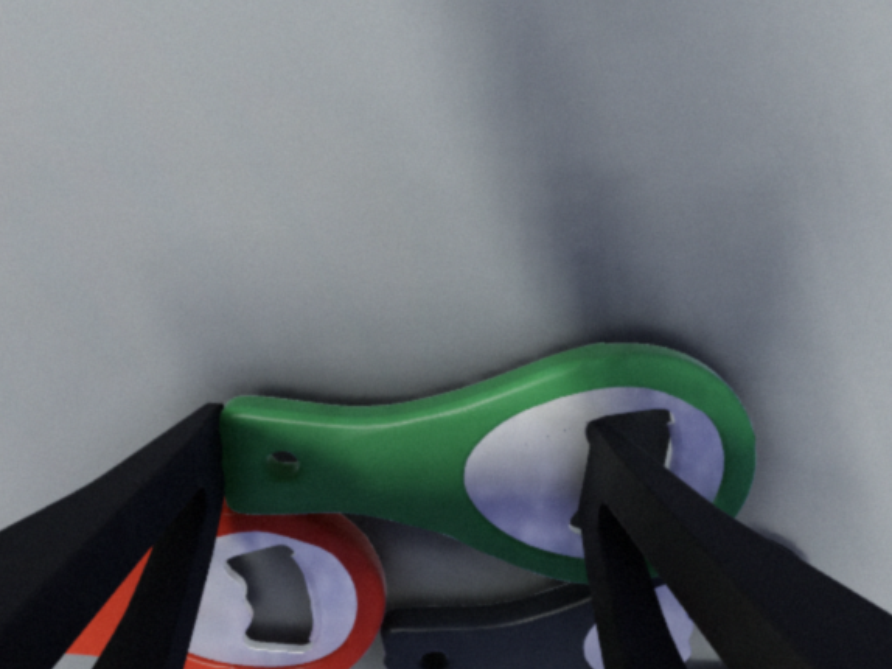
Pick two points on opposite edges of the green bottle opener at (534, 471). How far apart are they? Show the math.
Physical size ≈ 9.0 cm
Opposite edges: (248, 514), (754, 439)
Apparent size = √((754 − 248)² + (514 − 439)²) = 512 px
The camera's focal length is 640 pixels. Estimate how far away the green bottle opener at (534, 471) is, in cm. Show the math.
Depth = focal length × physical size ÷ apparent size = 640 × 9.0 ÷ 512 = 11.2 cm
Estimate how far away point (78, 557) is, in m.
0.066
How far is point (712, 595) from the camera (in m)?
0.070
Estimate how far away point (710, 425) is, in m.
0.110
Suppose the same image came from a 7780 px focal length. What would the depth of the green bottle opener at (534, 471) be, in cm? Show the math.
Depth = focal length × physical size ÷ apparent size = 7780 × 9.0 ÷ 512 = 136.8 cm
